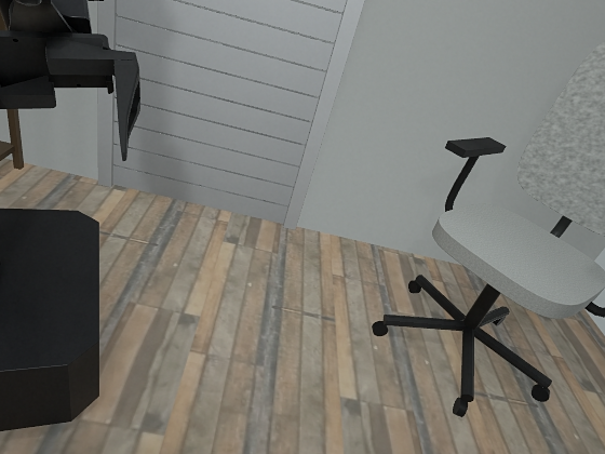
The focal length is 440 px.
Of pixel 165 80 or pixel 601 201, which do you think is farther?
pixel 165 80

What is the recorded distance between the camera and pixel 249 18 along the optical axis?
1622mm

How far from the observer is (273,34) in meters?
1.648

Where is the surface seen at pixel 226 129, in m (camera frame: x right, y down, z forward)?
(-0.320, -0.404, 1.837)

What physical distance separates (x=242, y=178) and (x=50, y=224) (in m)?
0.860

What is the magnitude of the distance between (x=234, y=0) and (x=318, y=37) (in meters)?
0.321

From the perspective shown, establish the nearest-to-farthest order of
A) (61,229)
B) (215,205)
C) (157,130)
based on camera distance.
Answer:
(61,229) → (157,130) → (215,205)

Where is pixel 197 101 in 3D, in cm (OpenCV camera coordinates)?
(-42.7, -50.3, 177.7)

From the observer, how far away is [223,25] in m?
1.634

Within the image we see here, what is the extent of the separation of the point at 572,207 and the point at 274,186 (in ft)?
3.688

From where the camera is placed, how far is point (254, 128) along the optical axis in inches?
72.17

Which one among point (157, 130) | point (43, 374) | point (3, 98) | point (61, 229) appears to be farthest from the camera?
point (157, 130)

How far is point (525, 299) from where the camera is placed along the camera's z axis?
48.23 inches

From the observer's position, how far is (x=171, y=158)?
1.908 metres

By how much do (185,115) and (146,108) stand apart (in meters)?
0.157

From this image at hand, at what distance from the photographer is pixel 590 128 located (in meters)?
1.456

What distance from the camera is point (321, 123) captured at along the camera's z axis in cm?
180.5

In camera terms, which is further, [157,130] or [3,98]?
[157,130]

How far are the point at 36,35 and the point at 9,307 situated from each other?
33.40 inches

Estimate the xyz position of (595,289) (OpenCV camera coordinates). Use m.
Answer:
(0.854, 0.183, 1.317)

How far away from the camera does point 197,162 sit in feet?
6.287

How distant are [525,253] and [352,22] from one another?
98.4 centimetres

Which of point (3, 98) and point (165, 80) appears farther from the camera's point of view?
point (165, 80)
